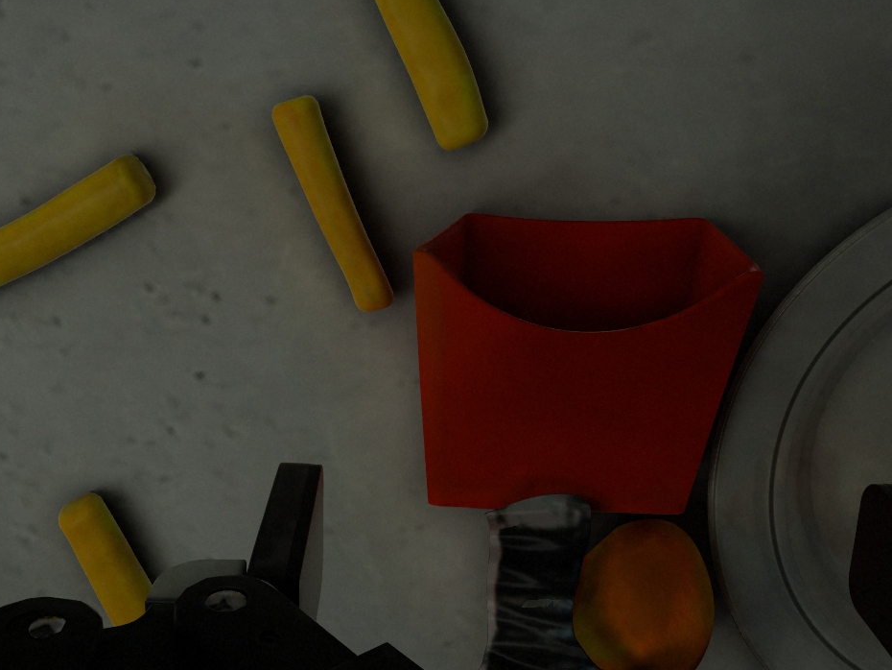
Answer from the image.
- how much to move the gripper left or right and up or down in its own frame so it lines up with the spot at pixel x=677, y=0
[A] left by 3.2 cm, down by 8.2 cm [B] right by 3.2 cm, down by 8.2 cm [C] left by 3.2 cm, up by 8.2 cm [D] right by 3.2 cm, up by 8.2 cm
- [D] right by 3.2 cm, up by 8.2 cm
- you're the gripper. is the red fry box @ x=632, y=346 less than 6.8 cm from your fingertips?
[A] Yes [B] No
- [A] Yes
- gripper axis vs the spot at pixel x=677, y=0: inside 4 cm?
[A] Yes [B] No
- [B] No
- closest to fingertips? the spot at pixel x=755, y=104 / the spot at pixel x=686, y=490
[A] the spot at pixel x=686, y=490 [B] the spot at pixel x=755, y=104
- [A] the spot at pixel x=686, y=490
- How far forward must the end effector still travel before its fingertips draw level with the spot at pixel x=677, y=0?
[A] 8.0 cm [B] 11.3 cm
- [A] 8.0 cm
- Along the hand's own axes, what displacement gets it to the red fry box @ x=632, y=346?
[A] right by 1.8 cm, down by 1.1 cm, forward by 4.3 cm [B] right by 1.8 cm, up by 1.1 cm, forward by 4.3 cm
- [B] right by 1.8 cm, up by 1.1 cm, forward by 4.3 cm
